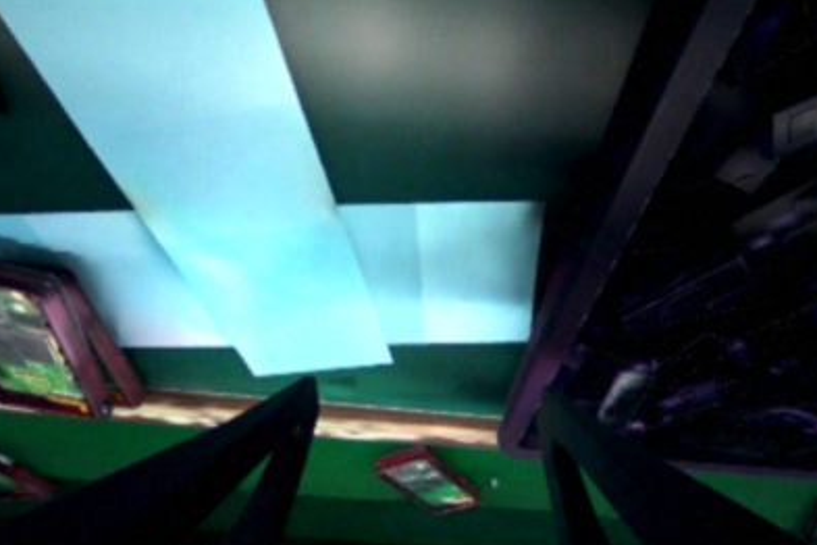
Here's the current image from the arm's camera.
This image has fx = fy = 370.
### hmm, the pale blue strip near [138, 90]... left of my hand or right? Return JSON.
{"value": "left"}

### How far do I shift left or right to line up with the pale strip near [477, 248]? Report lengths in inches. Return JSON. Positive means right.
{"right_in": 0.8}

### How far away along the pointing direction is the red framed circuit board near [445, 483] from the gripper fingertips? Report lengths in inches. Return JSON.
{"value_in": 5.4}

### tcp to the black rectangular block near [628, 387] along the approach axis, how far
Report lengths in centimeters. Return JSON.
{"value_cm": 4.7}

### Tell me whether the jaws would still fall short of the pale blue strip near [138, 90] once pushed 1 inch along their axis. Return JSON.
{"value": true}

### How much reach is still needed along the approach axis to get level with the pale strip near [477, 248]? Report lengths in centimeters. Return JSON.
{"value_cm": 7.8}

